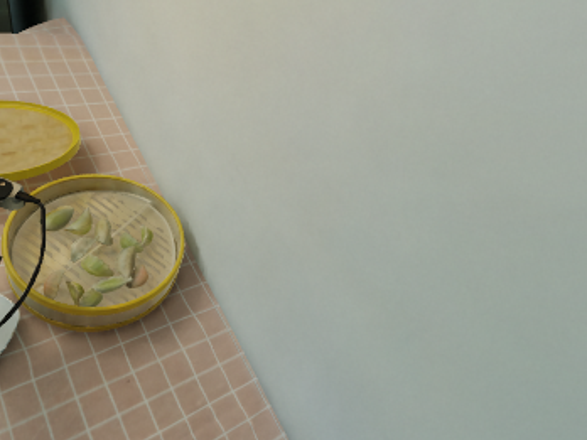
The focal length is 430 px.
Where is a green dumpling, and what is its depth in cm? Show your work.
Pixel: (103, 270)
Edge pixels: (82, 258), (109, 276)
Span in the image = √((109 - 82)² + (276 - 258)²) = 32 px
Real span ≈ 4.9 cm
Distance from the camera = focal length × real span / span in the image = 430 × 4.9 / 32 = 65.8 cm
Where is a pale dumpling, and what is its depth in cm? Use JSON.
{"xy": [129, 255], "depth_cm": 68.6}
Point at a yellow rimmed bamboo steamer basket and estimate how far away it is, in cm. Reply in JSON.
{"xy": [137, 307], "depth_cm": 64.8}
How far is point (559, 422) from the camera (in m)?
0.31
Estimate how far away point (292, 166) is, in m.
0.49
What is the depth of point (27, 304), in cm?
61.7
